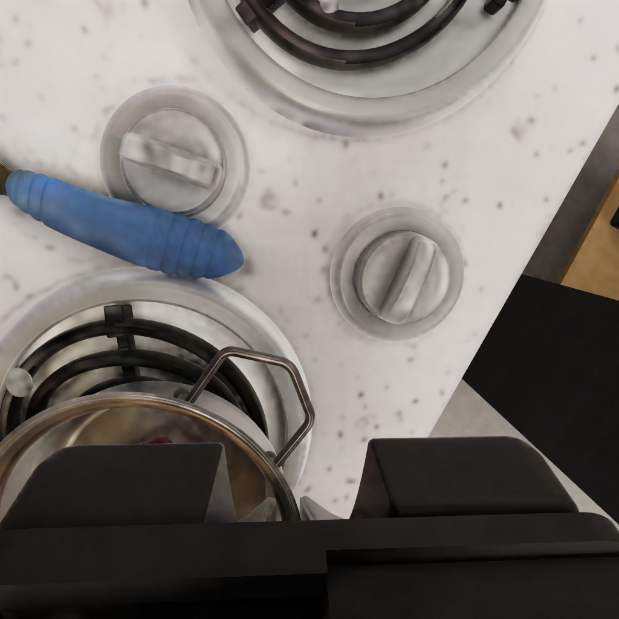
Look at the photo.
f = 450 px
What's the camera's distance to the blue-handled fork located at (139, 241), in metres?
The depth is 0.153 metres.
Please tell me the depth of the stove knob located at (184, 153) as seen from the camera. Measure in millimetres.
147 millimetres or so.
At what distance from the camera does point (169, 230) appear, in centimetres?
Roughly 15.4 centimetres from the viewpoint.
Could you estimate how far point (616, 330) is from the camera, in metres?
0.357 metres or so.
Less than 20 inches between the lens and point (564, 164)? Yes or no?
Yes.
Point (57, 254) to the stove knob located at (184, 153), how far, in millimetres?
67 millimetres
